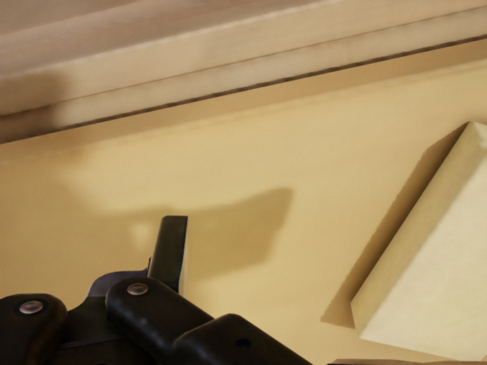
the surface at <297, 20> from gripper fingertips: 4.4 in
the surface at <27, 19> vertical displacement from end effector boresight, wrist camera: up: 1.8 in
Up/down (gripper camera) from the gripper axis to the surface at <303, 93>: up
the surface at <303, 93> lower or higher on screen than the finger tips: higher
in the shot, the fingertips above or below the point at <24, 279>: above
